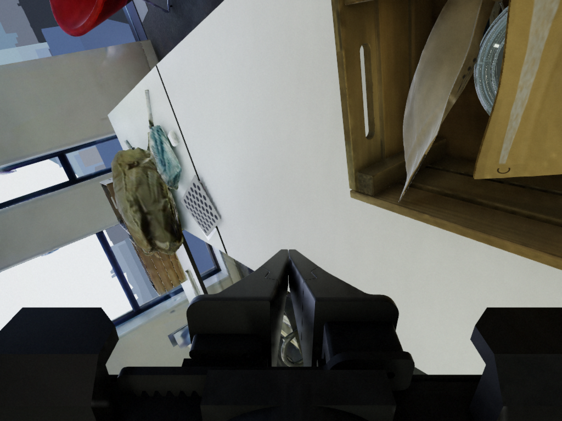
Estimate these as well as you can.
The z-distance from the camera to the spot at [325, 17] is 49.0 centimetres.
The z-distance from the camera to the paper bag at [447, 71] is 25.3 centimetres.
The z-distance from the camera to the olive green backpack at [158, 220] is 158.0 centimetres.
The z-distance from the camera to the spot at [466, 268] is 46.9 centimetres.
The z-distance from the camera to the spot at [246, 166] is 91.0 centimetres.
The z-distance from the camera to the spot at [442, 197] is 33.5 centimetres.
